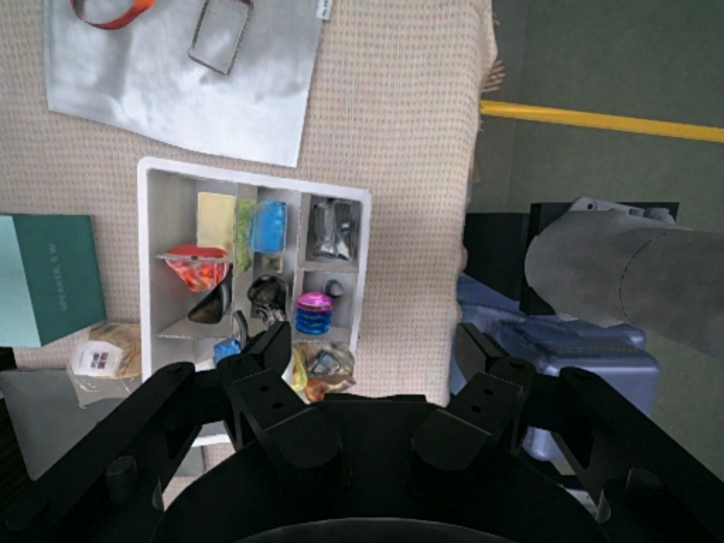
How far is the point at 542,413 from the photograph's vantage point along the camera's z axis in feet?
0.31

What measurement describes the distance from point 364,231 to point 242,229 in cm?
9.0

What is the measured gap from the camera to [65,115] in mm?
387

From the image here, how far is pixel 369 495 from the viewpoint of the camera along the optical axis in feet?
0.18

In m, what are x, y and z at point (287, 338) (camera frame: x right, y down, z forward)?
(-0.037, 0.034, 0.142)

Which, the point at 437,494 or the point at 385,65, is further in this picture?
the point at 385,65

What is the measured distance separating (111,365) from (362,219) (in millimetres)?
424

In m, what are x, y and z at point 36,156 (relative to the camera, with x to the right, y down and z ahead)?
(-0.456, -0.161, 0.396)

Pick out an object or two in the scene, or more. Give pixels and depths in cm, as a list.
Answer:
- red packet (191,272): 20.4 cm
- gray zip bag (153,82): 37.4 cm

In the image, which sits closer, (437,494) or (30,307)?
(437,494)

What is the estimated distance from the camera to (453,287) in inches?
17.78

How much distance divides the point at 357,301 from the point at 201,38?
15.85 inches

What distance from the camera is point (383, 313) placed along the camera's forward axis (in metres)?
0.46

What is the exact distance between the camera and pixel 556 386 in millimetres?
96

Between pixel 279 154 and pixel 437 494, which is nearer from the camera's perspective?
pixel 437 494

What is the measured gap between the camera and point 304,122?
39.7 centimetres

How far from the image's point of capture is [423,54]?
15.08 inches

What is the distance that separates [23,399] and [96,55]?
1.735 feet
